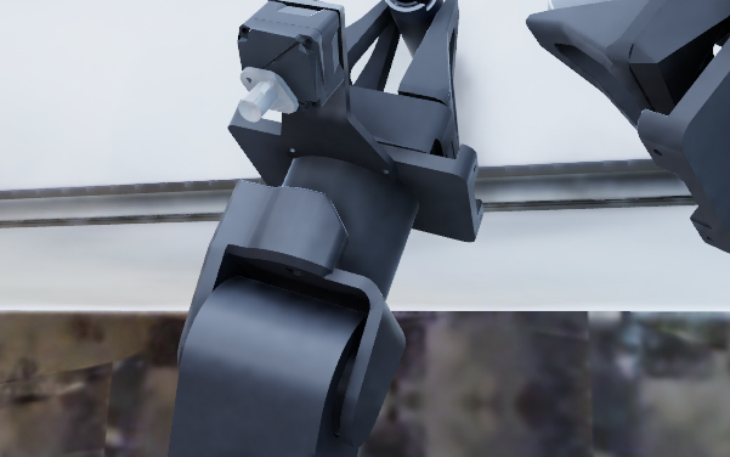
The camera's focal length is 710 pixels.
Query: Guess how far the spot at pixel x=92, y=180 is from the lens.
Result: approximately 15.9 inches
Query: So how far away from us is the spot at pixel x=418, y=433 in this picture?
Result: approximately 53.5 inches
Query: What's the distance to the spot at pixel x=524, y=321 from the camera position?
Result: approximately 53.2 inches
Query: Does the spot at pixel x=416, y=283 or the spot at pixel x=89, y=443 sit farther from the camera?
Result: the spot at pixel x=89, y=443
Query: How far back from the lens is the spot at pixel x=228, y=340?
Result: approximately 9.9 inches
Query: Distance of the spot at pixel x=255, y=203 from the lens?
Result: approximately 10.8 inches
